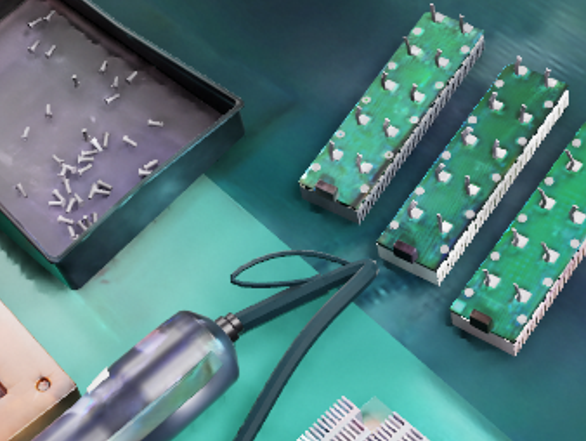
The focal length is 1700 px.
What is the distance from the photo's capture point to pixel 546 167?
43.19 inches

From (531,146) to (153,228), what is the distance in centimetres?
25.1

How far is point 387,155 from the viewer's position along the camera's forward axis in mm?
1095

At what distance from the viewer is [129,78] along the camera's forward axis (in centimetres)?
118.0

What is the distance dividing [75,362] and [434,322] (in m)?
0.225

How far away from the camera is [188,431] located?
102.5 centimetres

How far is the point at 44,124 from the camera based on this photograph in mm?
1174

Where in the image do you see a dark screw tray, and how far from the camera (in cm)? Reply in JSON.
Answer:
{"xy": [19, 92], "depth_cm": 119.4}

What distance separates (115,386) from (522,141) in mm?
307

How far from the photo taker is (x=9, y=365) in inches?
40.42

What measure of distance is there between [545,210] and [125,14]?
356mm

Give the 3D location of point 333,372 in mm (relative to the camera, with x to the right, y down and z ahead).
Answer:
(25, 92, 1034)

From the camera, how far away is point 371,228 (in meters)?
1.090

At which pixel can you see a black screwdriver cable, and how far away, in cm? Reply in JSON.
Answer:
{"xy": [273, 308], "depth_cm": 102.4}

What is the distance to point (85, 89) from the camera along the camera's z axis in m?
1.187

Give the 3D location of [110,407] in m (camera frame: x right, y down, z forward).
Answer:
(-0.105, 0.107, 0.978)

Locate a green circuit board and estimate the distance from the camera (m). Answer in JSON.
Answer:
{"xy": [401, 108], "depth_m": 1.115}
